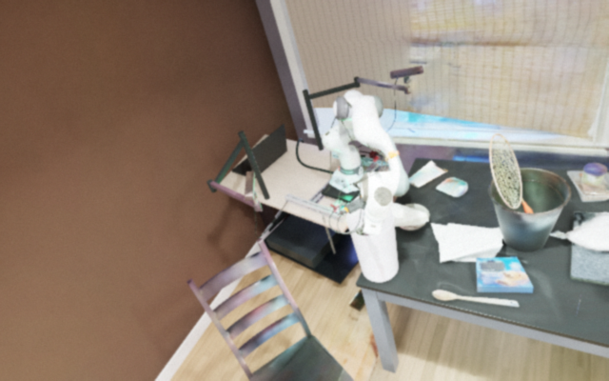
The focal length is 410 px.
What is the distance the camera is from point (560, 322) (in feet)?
4.783

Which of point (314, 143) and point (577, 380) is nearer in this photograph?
point (577, 380)

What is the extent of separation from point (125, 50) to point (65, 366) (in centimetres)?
156.6

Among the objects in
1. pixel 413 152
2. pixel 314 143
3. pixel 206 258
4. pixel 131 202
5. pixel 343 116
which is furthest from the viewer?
pixel 314 143

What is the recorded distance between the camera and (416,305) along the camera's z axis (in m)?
1.751

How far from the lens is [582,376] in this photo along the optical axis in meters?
1.990

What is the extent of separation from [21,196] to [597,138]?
300.5cm

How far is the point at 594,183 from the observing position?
1817 mm

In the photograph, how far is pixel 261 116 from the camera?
3.080 m

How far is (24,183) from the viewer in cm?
173.6

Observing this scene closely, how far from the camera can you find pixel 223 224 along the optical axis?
2.843 m

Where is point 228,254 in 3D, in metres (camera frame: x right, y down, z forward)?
(-0.537, 0.456, 2.929)

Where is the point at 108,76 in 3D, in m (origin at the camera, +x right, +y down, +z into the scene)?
(-0.952, -0.554, 2.010)

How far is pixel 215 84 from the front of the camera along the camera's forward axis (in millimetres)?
2637

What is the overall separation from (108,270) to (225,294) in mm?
962

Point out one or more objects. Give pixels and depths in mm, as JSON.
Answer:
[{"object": "folded white cloth", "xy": [470, 237], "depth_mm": 1793}, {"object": "badminton racket", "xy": [526, 210], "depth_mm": 1680}, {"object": "tall frosted plastic bin", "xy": [369, 257], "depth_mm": 1665}, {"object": "dark chair", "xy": [315, 364], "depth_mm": 1904}]

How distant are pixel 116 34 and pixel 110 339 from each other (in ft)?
5.110
